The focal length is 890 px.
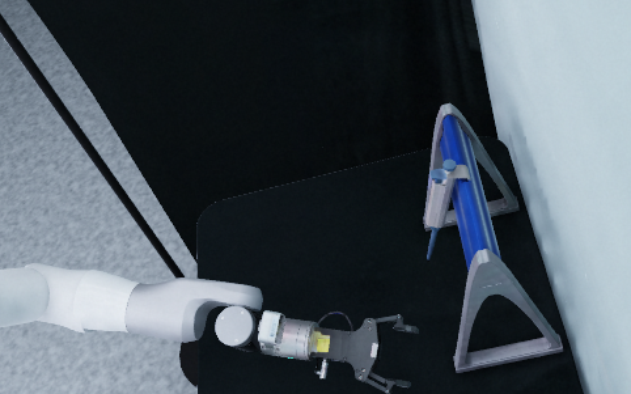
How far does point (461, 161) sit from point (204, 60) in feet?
2.34

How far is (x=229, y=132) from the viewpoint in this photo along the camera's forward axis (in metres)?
1.94

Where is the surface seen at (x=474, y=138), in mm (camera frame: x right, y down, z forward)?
(246, -91, 1365)

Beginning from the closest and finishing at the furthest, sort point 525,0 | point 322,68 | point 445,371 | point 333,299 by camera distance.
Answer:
1. point 525,0
2. point 445,371
3. point 333,299
4. point 322,68

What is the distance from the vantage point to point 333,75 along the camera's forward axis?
1.80 metres

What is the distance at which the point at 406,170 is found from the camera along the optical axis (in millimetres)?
1632

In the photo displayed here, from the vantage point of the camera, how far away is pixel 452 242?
150.6 centimetres

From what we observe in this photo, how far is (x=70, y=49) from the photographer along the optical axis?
5.749 feet

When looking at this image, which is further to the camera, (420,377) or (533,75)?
(420,377)

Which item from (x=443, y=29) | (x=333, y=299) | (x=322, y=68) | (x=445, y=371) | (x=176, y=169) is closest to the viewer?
(x=445, y=371)

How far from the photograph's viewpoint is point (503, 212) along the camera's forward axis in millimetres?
1509

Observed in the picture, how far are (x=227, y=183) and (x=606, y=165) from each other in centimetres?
143.2

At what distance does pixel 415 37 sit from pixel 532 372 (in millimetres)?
683

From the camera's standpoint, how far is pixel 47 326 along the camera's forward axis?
261.1 cm

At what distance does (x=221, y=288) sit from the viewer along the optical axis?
1.32 meters

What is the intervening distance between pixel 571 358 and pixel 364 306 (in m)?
0.34

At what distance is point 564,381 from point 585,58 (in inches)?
29.86

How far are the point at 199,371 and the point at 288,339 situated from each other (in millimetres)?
275

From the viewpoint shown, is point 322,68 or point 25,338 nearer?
point 322,68

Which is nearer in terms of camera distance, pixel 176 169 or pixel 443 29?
pixel 443 29

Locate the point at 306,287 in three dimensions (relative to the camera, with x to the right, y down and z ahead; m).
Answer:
(-0.015, 0.156, 1.530)

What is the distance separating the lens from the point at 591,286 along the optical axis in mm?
969

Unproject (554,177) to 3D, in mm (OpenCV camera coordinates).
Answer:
(285, -23, 1049)
